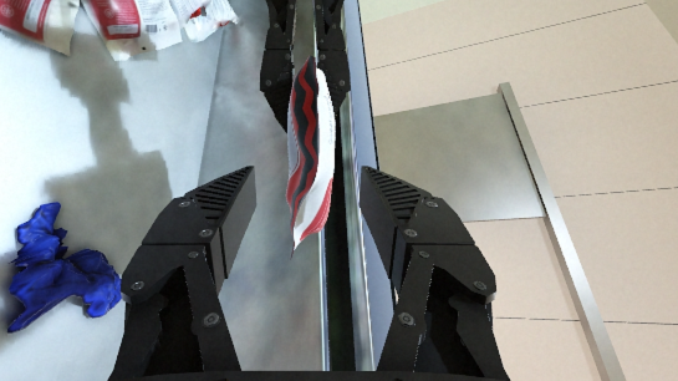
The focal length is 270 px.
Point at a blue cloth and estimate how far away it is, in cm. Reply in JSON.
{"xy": [46, 285], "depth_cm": 24.8}
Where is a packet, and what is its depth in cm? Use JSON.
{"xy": [131, 0], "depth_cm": 37.6}
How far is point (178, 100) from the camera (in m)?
0.469
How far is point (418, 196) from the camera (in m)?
0.127
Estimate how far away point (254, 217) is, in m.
0.411
